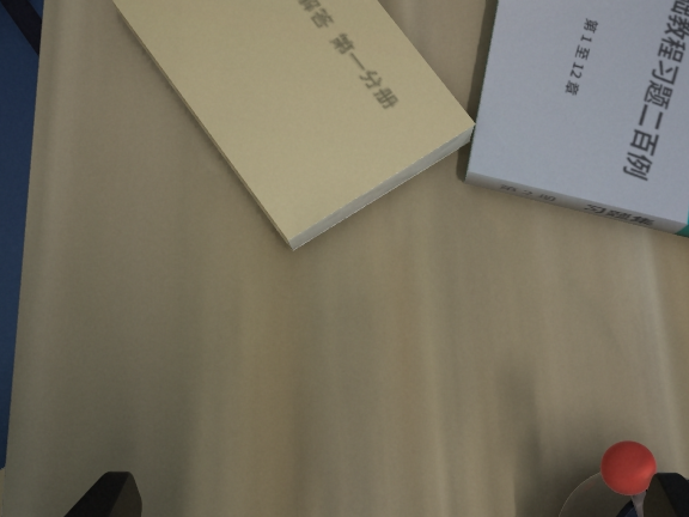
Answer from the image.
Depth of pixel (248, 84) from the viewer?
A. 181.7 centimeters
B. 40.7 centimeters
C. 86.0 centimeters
B
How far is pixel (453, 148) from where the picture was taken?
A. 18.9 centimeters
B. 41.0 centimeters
B
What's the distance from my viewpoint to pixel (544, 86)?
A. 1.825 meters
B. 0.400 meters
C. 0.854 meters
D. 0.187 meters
B
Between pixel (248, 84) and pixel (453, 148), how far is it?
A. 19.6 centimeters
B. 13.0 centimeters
B
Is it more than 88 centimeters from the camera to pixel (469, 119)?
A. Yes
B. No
B
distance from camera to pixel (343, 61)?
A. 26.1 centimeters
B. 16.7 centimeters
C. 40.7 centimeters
C
